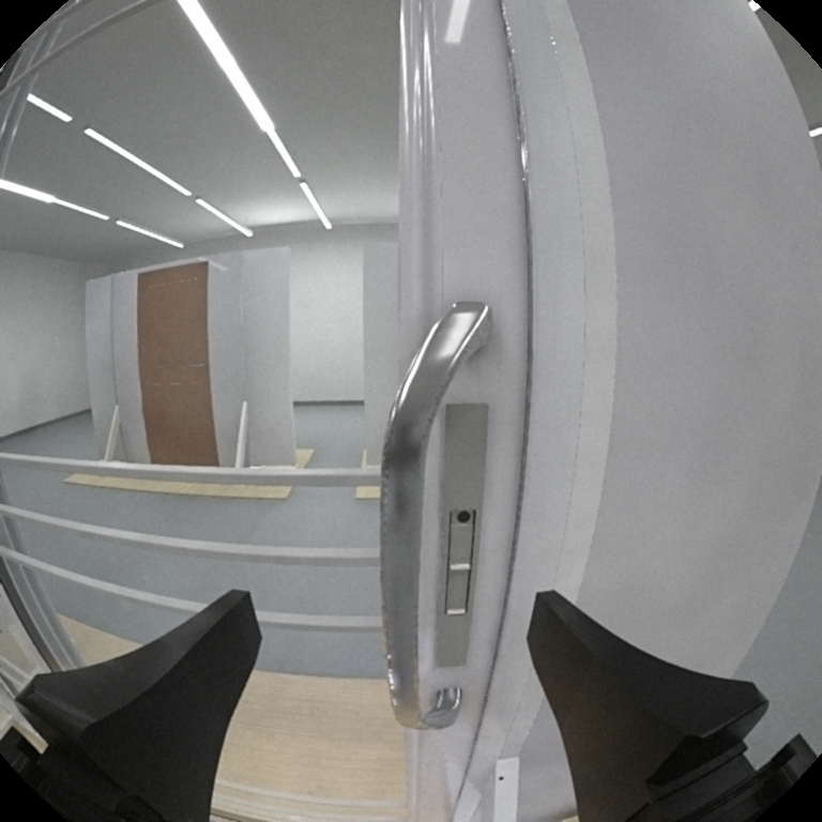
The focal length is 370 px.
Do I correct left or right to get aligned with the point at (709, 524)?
With respect to the fingers, the point at (709, 524) is located on the right.
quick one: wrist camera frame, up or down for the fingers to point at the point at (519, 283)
The gripper, to aim squarely at the point at (519, 283), must move in the image up.
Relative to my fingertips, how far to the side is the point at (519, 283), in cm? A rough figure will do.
The arm's lateral step to align the jaws with the point at (519, 283) is 7 cm right.
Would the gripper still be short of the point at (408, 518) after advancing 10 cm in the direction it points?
nope
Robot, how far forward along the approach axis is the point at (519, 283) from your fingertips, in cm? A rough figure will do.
Along the tool axis, the point at (519, 283) sits beyond the tool tip by 14 cm.
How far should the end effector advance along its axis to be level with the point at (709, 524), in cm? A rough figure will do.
Looking down the gripper's axis, the fingertips are behind the point at (709, 524) by 14 cm.
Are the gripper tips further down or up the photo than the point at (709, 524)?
The gripper tips are further down in the photo.
